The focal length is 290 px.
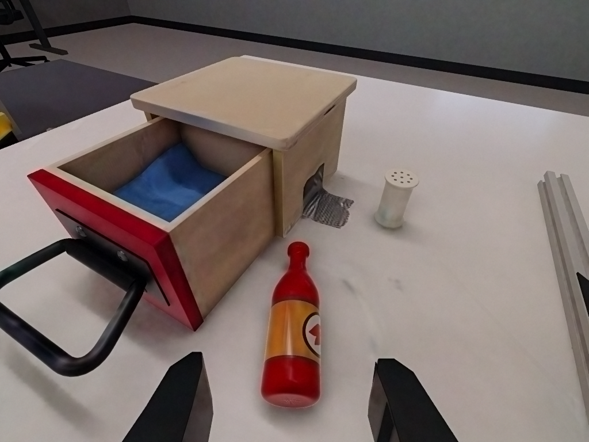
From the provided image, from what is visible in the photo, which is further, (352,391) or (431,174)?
(431,174)

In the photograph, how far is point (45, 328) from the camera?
201mm

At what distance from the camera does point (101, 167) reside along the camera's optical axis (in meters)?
0.214

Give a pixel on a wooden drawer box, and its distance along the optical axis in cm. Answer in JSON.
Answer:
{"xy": [207, 100], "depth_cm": 23.5}

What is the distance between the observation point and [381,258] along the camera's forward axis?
253mm

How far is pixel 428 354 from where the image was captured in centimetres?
19.3

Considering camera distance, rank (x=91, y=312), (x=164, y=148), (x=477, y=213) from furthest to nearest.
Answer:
(x=477, y=213), (x=164, y=148), (x=91, y=312)

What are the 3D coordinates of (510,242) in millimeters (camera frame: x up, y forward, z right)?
(-20, 270, 200)

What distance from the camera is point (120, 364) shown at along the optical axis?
7.26 inches

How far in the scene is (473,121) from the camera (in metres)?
0.467

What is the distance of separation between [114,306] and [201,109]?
16.0cm

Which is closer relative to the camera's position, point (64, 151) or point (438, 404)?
point (438, 404)

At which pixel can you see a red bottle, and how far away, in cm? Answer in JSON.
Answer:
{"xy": [283, 380], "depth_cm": 14.9}

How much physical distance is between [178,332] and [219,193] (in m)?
0.104

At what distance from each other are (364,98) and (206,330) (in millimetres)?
481

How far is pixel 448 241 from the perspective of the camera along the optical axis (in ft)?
0.884

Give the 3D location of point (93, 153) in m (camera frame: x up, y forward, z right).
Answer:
(0.047, 0.206, -0.142)

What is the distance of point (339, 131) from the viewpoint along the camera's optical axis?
308 millimetres

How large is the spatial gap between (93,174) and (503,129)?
1.746 feet
